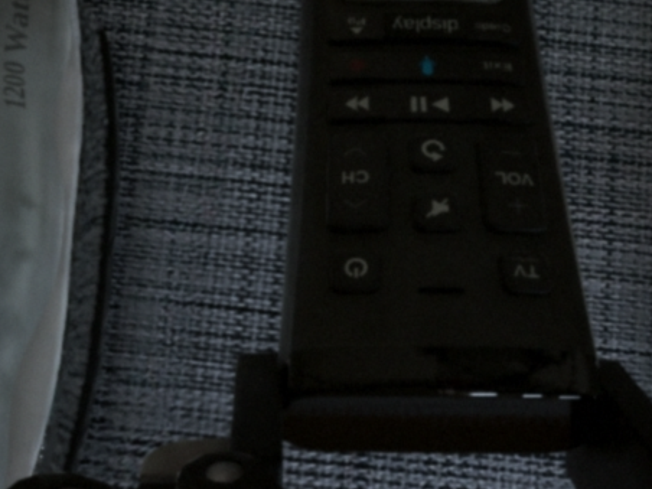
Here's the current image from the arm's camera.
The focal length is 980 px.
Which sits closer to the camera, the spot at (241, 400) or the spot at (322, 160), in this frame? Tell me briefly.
The nearer one is the spot at (241, 400).

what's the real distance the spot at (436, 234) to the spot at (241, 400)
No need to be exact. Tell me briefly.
4 cm

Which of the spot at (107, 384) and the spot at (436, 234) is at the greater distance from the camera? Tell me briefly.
Probably the spot at (107, 384).

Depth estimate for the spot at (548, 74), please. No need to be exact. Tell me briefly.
About 26 cm.

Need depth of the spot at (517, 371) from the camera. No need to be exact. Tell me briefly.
Its depth is about 15 cm.

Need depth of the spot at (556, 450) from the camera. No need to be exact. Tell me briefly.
It's 16 cm away.

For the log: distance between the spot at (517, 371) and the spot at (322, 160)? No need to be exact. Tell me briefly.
Around 5 cm.

